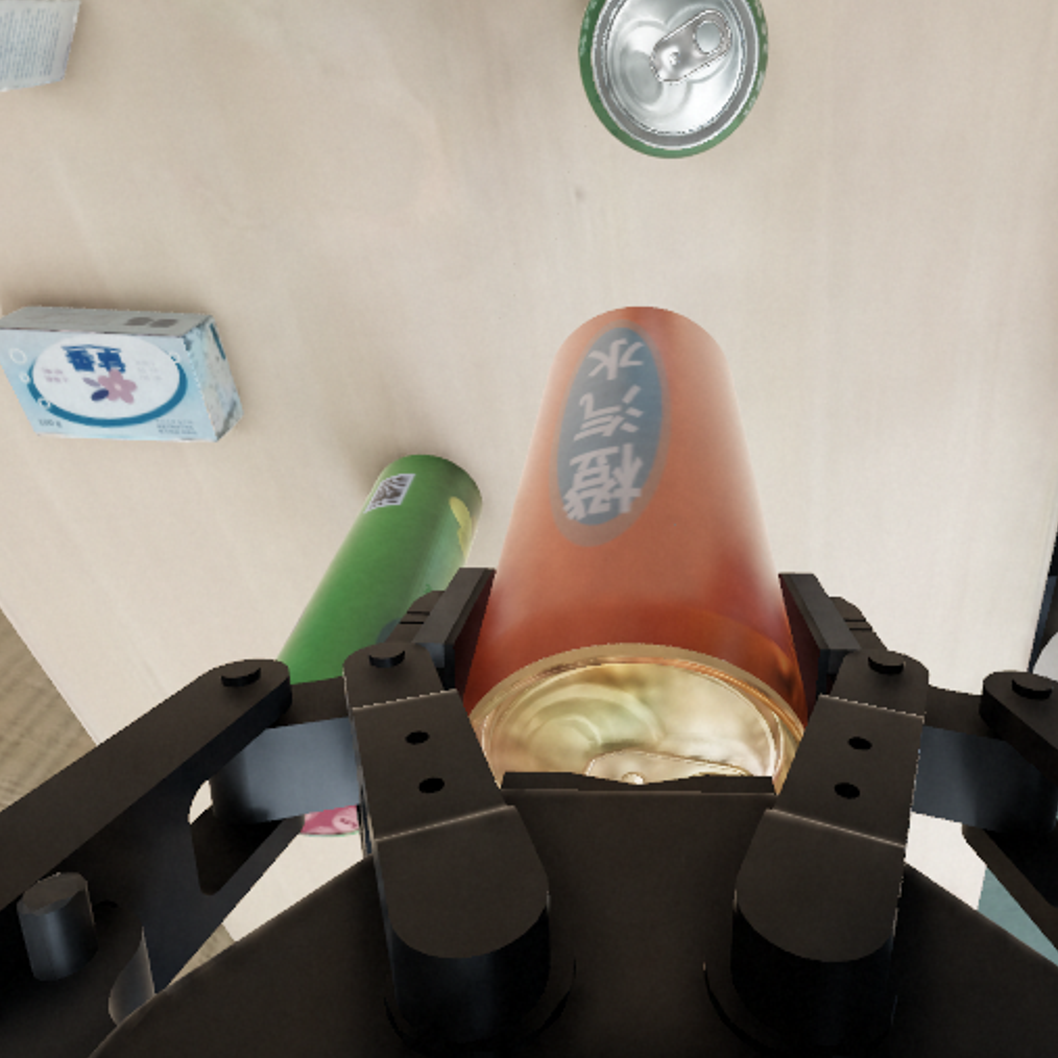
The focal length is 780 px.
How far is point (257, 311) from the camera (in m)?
0.419
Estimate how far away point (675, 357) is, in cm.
19.1
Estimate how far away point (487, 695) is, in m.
0.111
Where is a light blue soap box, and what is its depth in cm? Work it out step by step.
Location: (86, 362)
Edges: (111, 437), (115, 311)
Apparent size = √((115 − 111)² + (437 − 311)²) = 126 px
Actual size ≈ 6.7 cm
Depth = focal length × actual size ÷ apparent size = 780 × 6.7 ÷ 126 = 41.5 cm
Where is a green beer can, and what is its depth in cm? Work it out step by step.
Location: (666, 36)
Edges: (578, 49), (769, 49)
Apparent size = 769 − 578 = 191 px
Actual size ≈ 6.4 cm
Depth = focal length × actual size ÷ apparent size = 780 × 6.4 ÷ 191 = 26.1 cm
